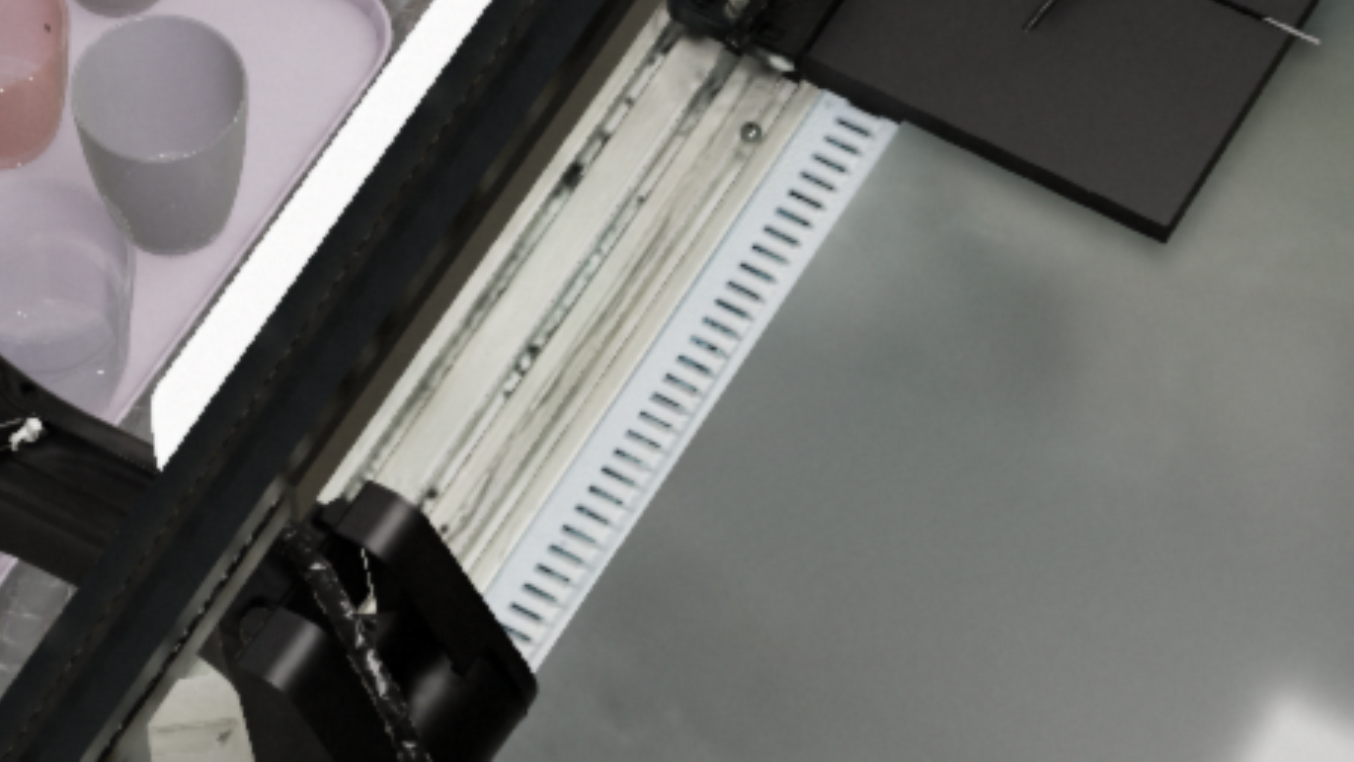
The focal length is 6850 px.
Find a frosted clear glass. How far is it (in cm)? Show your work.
Location: (170, 81)
Opposite edges: (159, 14), (159, 254)
Size in the image = 254 - 14 = 240 px
Physical size ≈ 11.0 cm
Distance = focal length × physical size / size in the image = 6850 × 11.0 / 240 = 314.0 cm
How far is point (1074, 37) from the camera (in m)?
3.070
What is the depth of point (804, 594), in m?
2.925
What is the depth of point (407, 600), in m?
2.521
